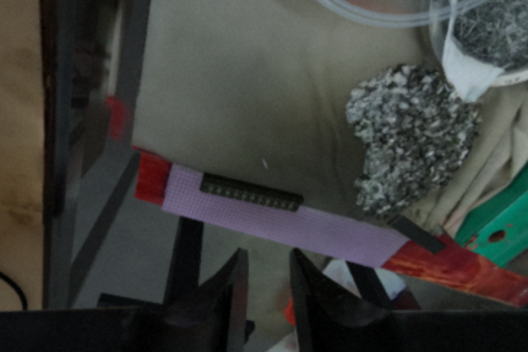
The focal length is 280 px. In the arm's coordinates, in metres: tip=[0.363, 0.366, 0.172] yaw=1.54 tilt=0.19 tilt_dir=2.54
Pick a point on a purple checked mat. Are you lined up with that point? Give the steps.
Purple checked mat: pixel (328, 237)
Where the gripper would land: (250, 147)
Error right in the picture ~ 0.079 m
Error up in the picture ~ -0.113 m
Picture right, in the arm's axes = (cos(yaw), sin(yaw)) = (cos(1.54), sin(1.54)) = (0.031, 1.000)
Picture up, in the arm's axes = (-sin(yaw), cos(yaw)) = (-1.000, 0.031)
Move = error right * picture right + error up * picture up = 0.079 * (0.031, 1.000) + (-0.113) * (-1.000, 0.031) = (0.115, 0.075) m
New position = tip + move = (0.363, 0.366) + (0.115, 0.075) = (0.478, 0.441) m
Length of the move = sqrt(0.115**2 + 0.075**2) = 0.137 m
Lined up (within 0.02 m)? 0.137 >= 0.02, so no
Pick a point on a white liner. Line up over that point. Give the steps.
White liner: pixel (458, 59)
Where the gripper would land: (250, 147)
Error right in the picture ~ 0.139 m
Error up in the picture ~ 0.061 m
Picture right, in the arm's axes = (cos(yaw), sin(yaw)) = (cos(1.54), sin(1.54)) = (0.031, 1.000)
Picture up, in the arm's axes = (-sin(yaw), cos(yaw)) = (-1.000, 0.031)
Move = error right * picture right + error up * picture up = 0.139 * (0.031, 1.000) + 0.061 * (-1.000, 0.031) = (-0.057, 0.141) m
New position = tip + move = (0.363, 0.366) + (-0.057, 0.141) = (0.306, 0.507) m
Length of the move = sqrt((-0.057)**2 + 0.141**2) = 0.152 m
Already lined up (within 0.02 m)? 0.152 >= 0.02, so no
